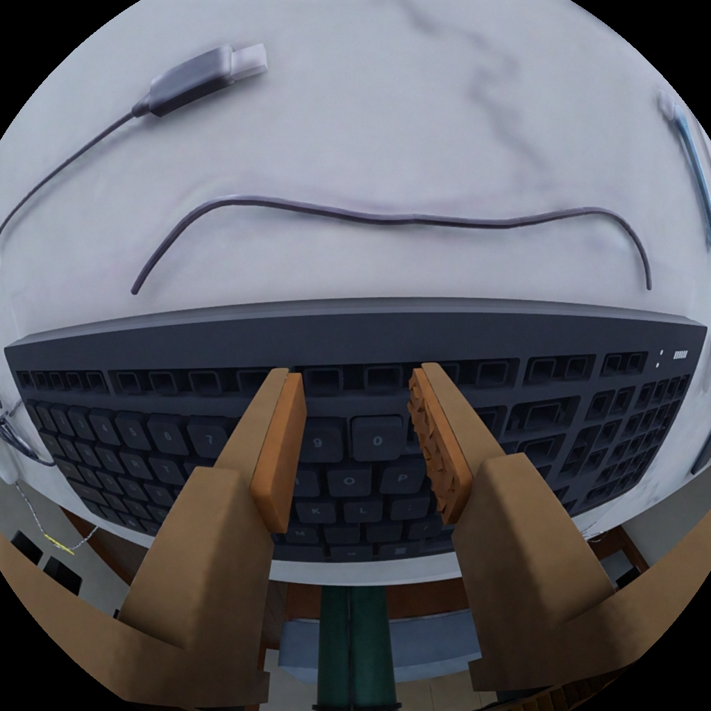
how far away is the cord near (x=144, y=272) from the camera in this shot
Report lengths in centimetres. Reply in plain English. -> From where the picture was taken, the cord near (x=144, y=272) is about 7.9 centimetres away.
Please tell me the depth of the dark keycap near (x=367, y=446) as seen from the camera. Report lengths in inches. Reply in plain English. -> Along the camera's viewing axis, the dark keycap near (x=367, y=446) is 3.5 inches out.
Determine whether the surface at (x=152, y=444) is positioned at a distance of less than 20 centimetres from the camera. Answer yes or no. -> Yes.
